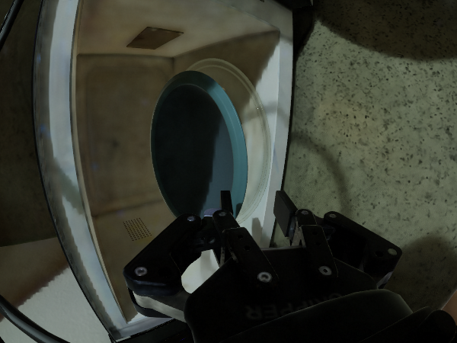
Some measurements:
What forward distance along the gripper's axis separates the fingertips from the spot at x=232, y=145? 3.8cm
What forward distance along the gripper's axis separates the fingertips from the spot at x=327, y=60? 7.6cm
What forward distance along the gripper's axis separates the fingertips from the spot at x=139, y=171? 25.8cm
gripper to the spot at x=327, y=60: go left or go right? Right
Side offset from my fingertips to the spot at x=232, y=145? Left 1.4cm
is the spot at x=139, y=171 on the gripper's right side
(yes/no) No
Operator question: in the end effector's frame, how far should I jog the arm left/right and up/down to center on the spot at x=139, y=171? Left 19.5cm and down 6.2cm
